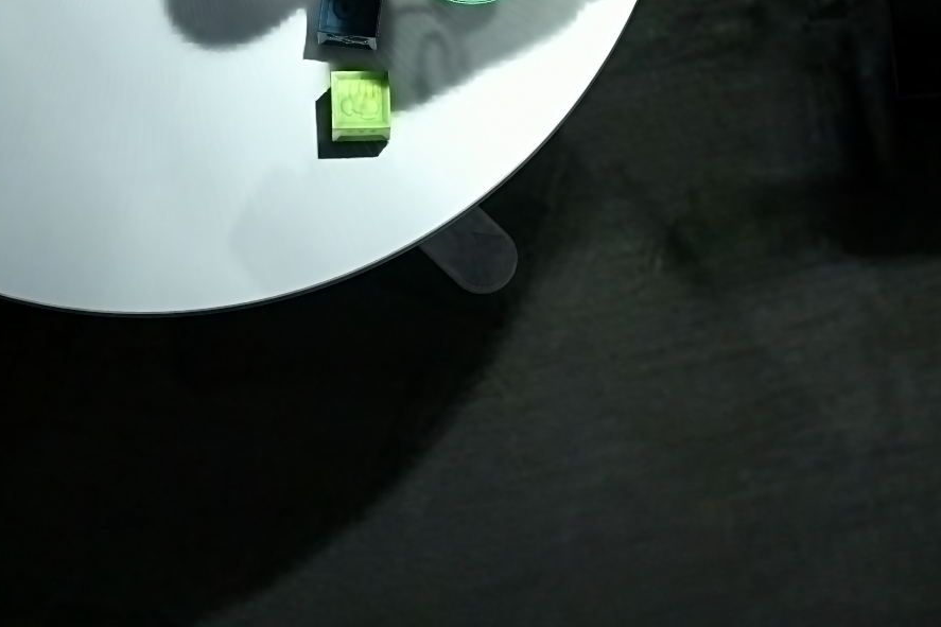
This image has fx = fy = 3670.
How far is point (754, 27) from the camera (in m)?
4.156
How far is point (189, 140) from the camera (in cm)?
339.7
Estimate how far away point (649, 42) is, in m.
4.157
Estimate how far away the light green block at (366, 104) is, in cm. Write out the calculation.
Physical span: about 5.4 cm
Edge pixels: (331, 106), (390, 104)
Span in the image = sqrt((390 - 331)^2 + (106 - 104)^2) = 59 px
Distance from the camera = focal length * physical span / span in the image = 3670 * 5.4 / 59 = 335.9 cm
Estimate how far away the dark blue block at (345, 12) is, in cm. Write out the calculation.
Physical span: about 5.4 cm
Edge pixels: (320, 9), (379, 16)
Span in the image = sqrt((379 - 320)^2 + (16 - 9)^2) = 59 px
Distance from the camera = focal length * physical span / span in the image = 3670 * 5.4 / 59 = 335.9 cm
